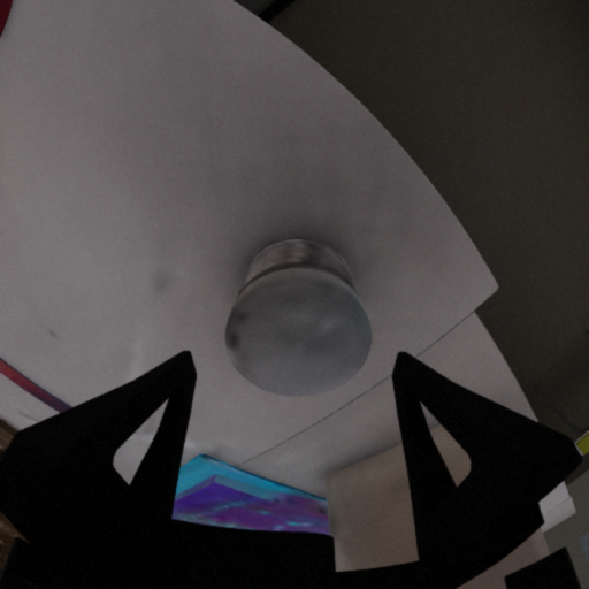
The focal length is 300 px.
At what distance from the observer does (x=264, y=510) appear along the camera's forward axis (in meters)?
0.292

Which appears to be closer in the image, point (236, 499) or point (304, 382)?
point (304, 382)

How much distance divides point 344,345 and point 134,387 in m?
0.080

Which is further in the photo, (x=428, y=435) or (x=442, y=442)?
(x=442, y=442)

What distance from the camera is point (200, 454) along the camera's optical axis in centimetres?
25.6

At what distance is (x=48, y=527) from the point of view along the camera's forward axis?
28 mm

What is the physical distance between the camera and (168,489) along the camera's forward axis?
82 millimetres

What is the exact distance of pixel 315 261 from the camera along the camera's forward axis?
0.125 m

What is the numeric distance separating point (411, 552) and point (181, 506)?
0.299 metres

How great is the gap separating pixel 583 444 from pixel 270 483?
5.616ft

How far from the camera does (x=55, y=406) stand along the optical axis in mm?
237

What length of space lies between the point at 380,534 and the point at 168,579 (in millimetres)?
246

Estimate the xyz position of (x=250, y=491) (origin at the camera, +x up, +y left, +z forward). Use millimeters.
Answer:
(-214, 48, 275)

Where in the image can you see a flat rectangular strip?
(13, 376)

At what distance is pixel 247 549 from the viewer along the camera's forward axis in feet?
0.104

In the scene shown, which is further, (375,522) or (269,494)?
(269,494)

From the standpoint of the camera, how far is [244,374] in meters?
0.128

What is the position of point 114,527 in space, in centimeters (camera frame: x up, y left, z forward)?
(-3.7, 2.9, 3.2)
